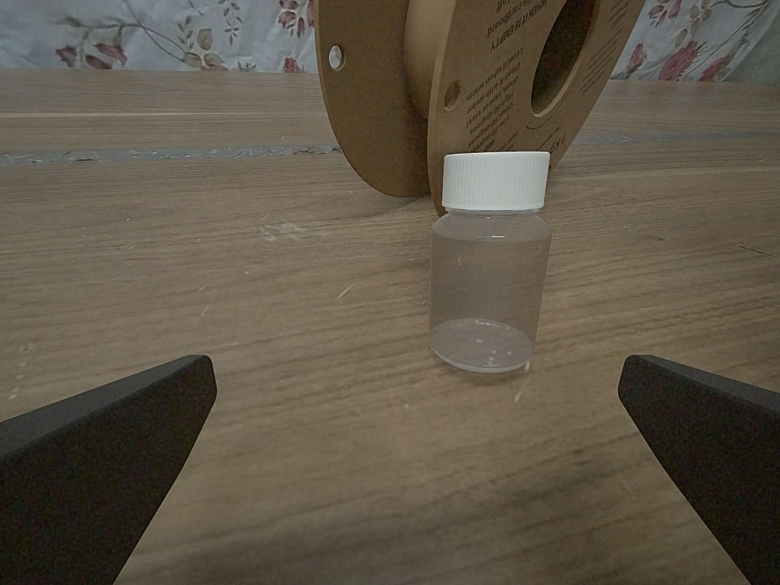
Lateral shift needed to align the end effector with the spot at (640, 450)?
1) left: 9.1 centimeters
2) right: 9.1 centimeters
2) right: 9.1 centimeters
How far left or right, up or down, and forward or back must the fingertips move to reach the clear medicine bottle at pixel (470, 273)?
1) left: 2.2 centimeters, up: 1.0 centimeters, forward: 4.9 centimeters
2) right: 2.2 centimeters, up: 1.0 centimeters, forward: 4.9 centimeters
2) right: 2.2 centimeters, up: 1.0 centimeters, forward: 4.9 centimeters
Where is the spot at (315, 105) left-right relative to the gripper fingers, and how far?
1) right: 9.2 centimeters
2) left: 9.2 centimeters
2) left: 9.2 centimeters
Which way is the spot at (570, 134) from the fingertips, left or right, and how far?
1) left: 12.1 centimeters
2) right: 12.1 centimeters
2) right: 12.1 centimeters
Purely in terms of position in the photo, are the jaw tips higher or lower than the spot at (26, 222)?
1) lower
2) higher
1) lower
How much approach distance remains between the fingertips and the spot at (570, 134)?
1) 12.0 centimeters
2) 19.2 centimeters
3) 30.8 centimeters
2) 19.2 centimeters
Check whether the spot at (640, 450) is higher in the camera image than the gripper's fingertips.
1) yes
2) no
2) no
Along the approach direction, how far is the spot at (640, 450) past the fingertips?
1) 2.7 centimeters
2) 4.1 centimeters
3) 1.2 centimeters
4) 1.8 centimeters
2) 4.1 centimeters
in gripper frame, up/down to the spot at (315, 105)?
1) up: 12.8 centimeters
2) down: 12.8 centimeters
1) up: 12.8 centimeters
